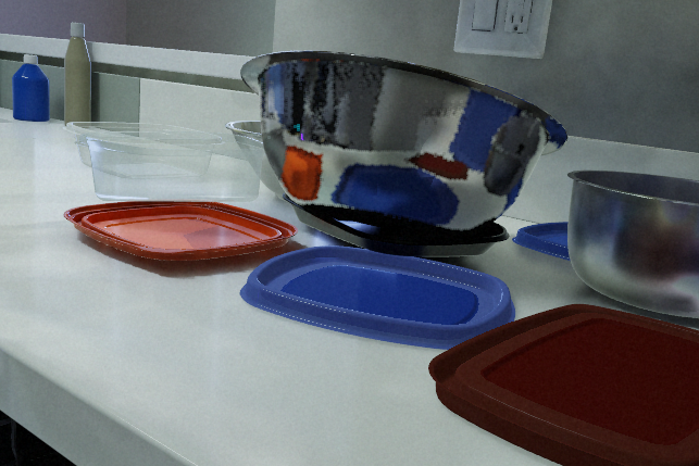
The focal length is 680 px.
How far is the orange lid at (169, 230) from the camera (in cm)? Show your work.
Actual span: about 17.8 cm
Opposite edges: (79, 230), (297, 230)
Apparent span = 297 - 79 = 218 px
Depth = focal length * actual span / apparent span = 680 * 17.8 / 218 = 55.5 cm
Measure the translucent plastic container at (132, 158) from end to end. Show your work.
Actual span: about 16.6 cm
Opposite edges: (91, 166), (261, 166)
Apparent span = 261 - 91 = 170 px
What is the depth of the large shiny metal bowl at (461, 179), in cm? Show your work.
Actual span: about 22.0 cm
Opposite edges: (260, 115), (530, 175)
Apparent span = sqrt((530 - 260)^2 + (175 - 115)^2) = 277 px
Depth = focal length * actual span / apparent span = 680 * 22.0 / 277 = 54.0 cm
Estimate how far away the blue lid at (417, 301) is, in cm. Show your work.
Actual span: about 18.3 cm
Opposite edges: (250, 274), (514, 318)
Apparent span = sqrt((514 - 250)^2 + (318 - 274)^2) = 268 px
Depth = focal length * actual span / apparent span = 680 * 18.3 / 268 = 46.4 cm
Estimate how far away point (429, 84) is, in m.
0.47
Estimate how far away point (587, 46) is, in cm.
79.6
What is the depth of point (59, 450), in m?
0.33
